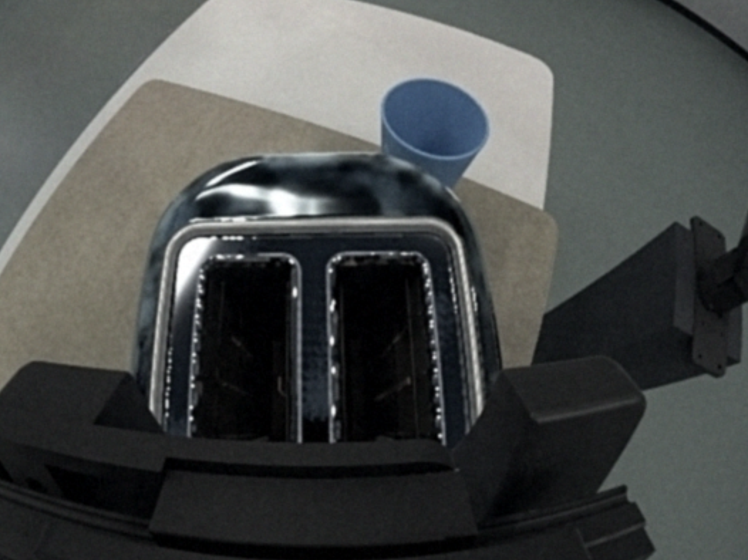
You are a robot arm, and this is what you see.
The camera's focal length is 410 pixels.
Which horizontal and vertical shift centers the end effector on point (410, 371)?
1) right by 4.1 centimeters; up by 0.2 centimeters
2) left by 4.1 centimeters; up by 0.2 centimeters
1
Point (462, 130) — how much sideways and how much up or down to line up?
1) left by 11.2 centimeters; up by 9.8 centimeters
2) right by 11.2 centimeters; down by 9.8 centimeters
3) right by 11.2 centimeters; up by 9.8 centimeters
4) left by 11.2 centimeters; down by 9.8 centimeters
3
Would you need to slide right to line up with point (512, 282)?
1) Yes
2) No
1
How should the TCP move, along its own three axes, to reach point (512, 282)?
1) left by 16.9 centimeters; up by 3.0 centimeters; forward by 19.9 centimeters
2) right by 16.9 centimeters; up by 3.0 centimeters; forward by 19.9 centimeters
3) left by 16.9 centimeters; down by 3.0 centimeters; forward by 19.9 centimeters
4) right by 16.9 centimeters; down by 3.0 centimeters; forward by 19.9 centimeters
4
